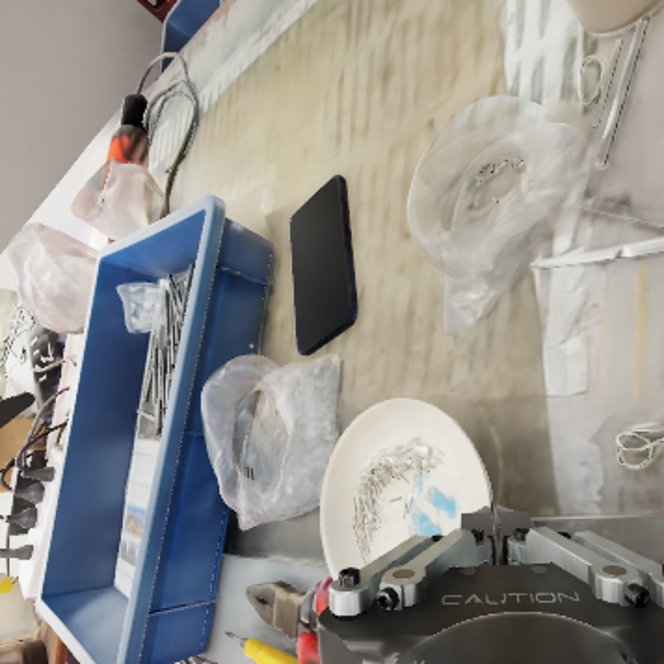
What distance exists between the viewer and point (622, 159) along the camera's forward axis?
0.261m

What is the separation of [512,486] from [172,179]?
0.656 metres

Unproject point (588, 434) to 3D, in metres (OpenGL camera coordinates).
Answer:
(0.144, -0.059, -0.233)

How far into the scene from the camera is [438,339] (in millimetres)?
337

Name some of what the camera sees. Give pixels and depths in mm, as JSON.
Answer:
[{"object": "white plate", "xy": [371, 432], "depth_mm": 281}, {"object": "phone", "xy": [322, 265], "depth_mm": 457}]

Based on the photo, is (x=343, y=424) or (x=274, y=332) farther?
(x=274, y=332)

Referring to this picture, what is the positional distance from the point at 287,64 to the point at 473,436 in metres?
0.484

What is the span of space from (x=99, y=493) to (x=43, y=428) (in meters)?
0.410

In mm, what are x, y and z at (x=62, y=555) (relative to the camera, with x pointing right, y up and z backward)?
(-293, -275, -631)

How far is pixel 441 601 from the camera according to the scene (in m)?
0.108

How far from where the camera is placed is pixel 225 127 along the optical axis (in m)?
0.694

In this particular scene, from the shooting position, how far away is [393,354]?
14.56 inches

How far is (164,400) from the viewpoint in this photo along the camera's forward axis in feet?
2.072

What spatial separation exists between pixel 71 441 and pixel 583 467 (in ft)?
1.976

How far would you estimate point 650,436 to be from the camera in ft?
0.681

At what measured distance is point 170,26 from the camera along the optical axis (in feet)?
4.385
